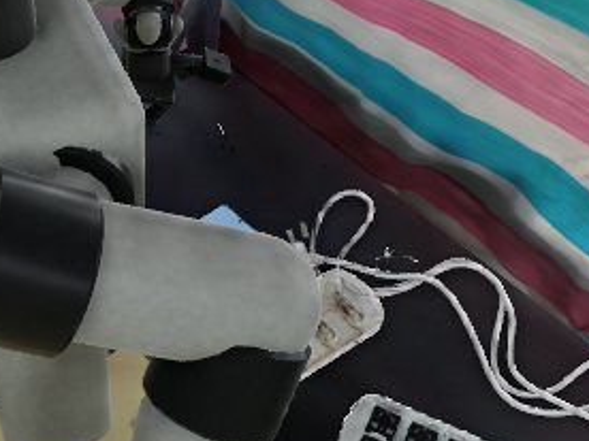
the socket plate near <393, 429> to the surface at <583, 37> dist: 46.1 centimetres
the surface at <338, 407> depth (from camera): 118.3 centimetres
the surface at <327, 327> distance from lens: 121.9 centimetres
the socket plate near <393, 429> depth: 116.3 centimetres
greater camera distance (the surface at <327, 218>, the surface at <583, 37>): the surface at <327, 218>
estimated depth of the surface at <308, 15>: 130.5 centimetres
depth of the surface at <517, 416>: 120.2 centimetres
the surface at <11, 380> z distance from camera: 75.5 centimetres
